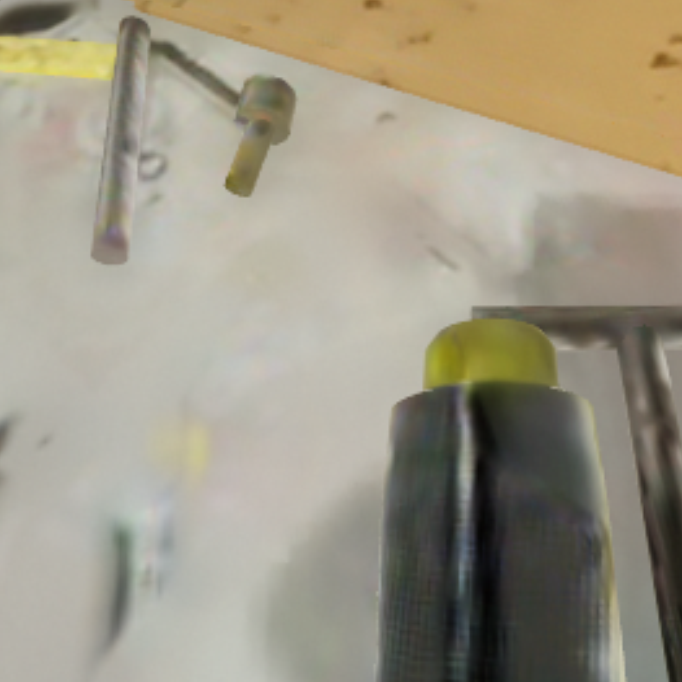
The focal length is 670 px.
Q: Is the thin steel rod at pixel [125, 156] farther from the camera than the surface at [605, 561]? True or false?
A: True
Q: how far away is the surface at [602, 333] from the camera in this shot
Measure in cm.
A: 13.5 centimetres from the camera.
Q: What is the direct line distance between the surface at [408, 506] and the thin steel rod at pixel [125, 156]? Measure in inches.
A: The distance is about 4.6 inches.
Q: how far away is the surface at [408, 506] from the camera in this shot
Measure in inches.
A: It's roughly 4.2 inches from the lens.
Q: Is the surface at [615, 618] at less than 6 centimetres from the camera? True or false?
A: False
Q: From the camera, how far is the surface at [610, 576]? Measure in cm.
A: Approximately 10.2 centimetres.
